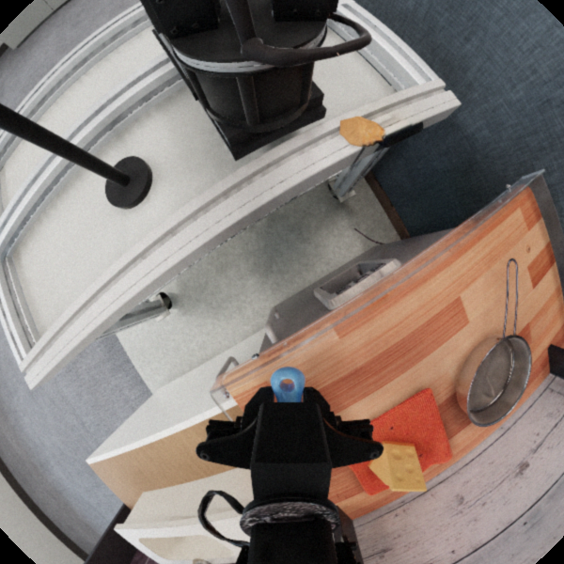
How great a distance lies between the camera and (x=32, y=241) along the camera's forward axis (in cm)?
25.0

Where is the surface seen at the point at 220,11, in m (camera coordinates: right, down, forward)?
(-0.037, -0.156, 0.089)

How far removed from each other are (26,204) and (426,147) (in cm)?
67.2

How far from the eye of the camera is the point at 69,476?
844mm

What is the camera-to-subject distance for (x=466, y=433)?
0.209m

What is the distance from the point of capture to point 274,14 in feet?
0.280

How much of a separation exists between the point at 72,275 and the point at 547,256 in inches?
23.13

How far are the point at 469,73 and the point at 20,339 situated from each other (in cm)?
72.2

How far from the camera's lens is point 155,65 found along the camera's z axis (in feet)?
0.652

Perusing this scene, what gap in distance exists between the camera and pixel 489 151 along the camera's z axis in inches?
10.88

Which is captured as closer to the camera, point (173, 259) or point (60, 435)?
point (173, 259)

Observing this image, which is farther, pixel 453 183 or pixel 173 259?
pixel 453 183

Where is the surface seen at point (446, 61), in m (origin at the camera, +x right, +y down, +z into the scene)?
(0.244, -0.328, 0.230)

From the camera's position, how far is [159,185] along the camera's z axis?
0.802ft

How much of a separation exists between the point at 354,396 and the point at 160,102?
15.07 inches

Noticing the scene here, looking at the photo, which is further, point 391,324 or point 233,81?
point 391,324

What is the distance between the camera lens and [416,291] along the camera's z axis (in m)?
0.202
